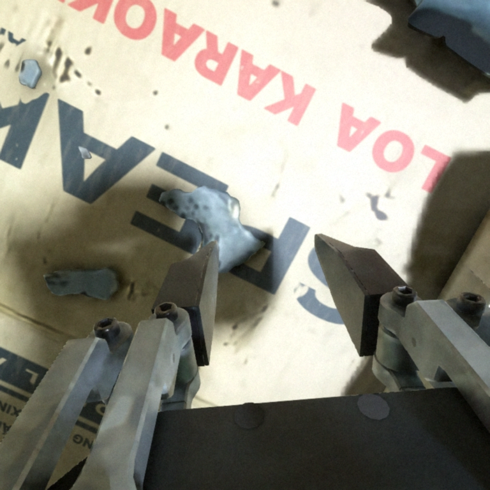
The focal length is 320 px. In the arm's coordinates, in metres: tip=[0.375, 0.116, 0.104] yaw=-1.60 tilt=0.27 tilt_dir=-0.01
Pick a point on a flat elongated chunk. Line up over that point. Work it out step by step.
Flat elongated chunk: pixel (64, 284)
Spot straight below the gripper: (261, 231)
Offset right in the picture ≈ -0.119 m
Offset up in the picture ≈ -0.022 m
Picture right, in the arm's axes = (cos(yaw), sin(yaw)) = (cos(-1.60), sin(-1.60)) = (-0.029, -1.000)
Picture up, in the arm's axes = (-sin(yaw), cos(yaw)) = (1.000, -0.029)
Move = offset right * picture right + offset up * picture up = -0.119 * (-0.029, -1.000) + (-0.022) * (1.000, -0.029) = (-0.019, 0.120) m
Goal = tip + move = (0.375, 0.116) + (-0.019, 0.120) = (0.356, 0.236) m
Length of the move = sqrt((-0.019)^2 + 0.120^2) = 0.121 m
Lined up before the move (within 0.02 m)? 0.121 >= 0.02, so no
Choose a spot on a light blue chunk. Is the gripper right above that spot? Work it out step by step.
Light blue chunk: pixel (29, 66)
Spot straight below the gripper: (261, 231)
Offset right in the picture ≈ -0.121 m
Offset up in the picture ≈ 0.101 m
Picture right, in the arm's axes = (cos(yaw), sin(yaw)) = (cos(-1.60), sin(-1.60)) = (-0.029, -1.000)
Picture up, in the arm's axes = (-sin(yaw), cos(yaw)) = (1.000, -0.029)
Move = offset right * picture right + offset up * picture up = -0.121 * (-0.029, -1.000) + 0.101 * (1.000, -0.029) = (0.105, 0.118) m
Goal = tip + move = (0.375, 0.116) + (0.105, 0.118) = (0.480, 0.234) m
Length of the move = sqrt(0.105^2 + 0.118^2) = 0.158 m
Lined up (within 0.02 m)? 0.158 >= 0.02, so no
